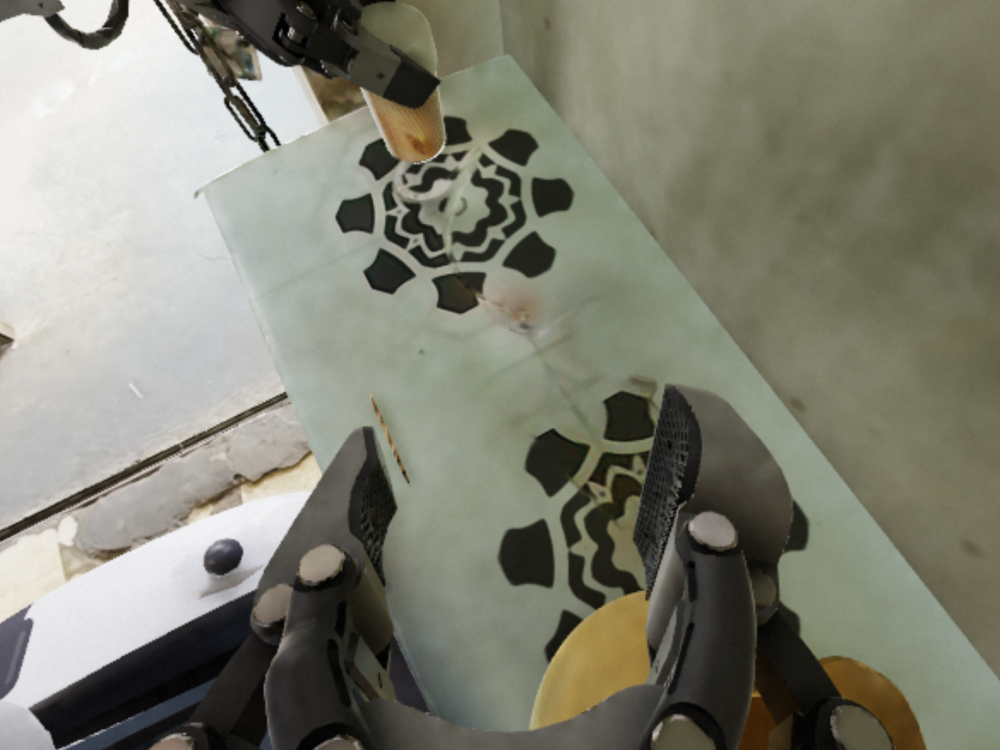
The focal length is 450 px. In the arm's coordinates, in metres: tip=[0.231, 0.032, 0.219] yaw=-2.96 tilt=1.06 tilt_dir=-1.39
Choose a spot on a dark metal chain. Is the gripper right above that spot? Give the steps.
Dark metal chain: pixel (192, 17)
Where the gripper would land: (527, 487)
Error right in the picture: about -0.228 m
Error up in the picture: about 0.343 m
Picture right, in the arm's axes = (cos(yaw), sin(yaw)) = (cos(-2.96), sin(-2.96)) = (-0.984, -0.181)
Picture up, in the arm's axes = (-sin(yaw), cos(yaw)) = (0.181, -0.984)
Move = error right * picture right + error up * picture up = -0.228 * (-0.984, -0.181) + 0.343 * (0.181, -0.984) = (0.286, -0.296) m
New position = tip + move = (0.231, 0.032) + (0.286, -0.296) = (0.517, -0.264) m
Length of the move = sqrt(0.286^2 + (-0.296)^2) = 0.412 m
Lined up (within 0.02 m)? 0.412 >= 0.02, so no
